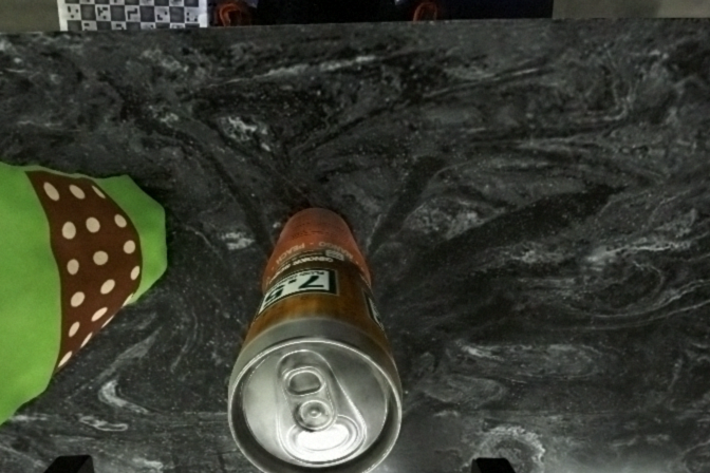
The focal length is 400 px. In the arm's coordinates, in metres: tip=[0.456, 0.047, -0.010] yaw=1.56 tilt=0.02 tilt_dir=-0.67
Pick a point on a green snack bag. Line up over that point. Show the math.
Green snack bag: at (31, 239)
Going straight down, the gripper lands at: (290, 405)
Gap right in the image ≈ -0.158 m
Gap up in the image ≈ 0.029 m
Image right, in the arm's axes = (cos(yaw), sin(yaw)) = (cos(1.56), sin(1.56)) = (0.011, 1.000)
Image up, in the arm's axes = (-sin(yaw), cos(yaw)) = (-1.000, 0.011)
Move = gap right × image right + gap up × image up = -0.158 × (0.011, 1.000) + 0.029 × (-1.000, 0.011) = (-0.031, -0.158) m
Target = tip + move = (0.456, 0.047) + (-0.031, -0.158) = (0.425, -0.111) m
Distance to move = √((-0.031)² + (-0.158)²) = 0.161 m
Lined up before the move (within 0.02 m)? 0.161 ≥ 0.02, so no
